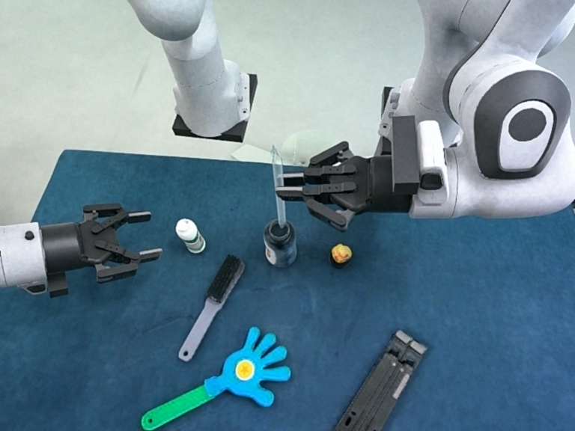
> Judging from the image, how far is the long dark bar located at (376, 390) from the spot at pixel (478, 295), in mm? Tell me briefly.
275 mm
> From the camera, how far is the wrapped plastic straw located at (278, 161), in mm? Tell me briefly.
About 433 mm.
> From where this photo was taken, how far away is the long dark bar located at (376, 390), in mm? Tell me briefly.
Roughly 603 mm.
> So how far away from us is the spot at pixel (76, 193) in this picture, in mm? Tell me briefly.
Depth: 807 mm.
> Which is the closer of the two, the white bottle located at (195, 245) or the spot at pixel (284, 376)? Answer in a sentence.
The spot at pixel (284, 376) is nearer the lens.
> Hey, which is nearer the camera, the spot at pixel (202, 380) or the spot at pixel (482, 155)? Answer in a sentence.
The nearer one is the spot at pixel (482, 155).
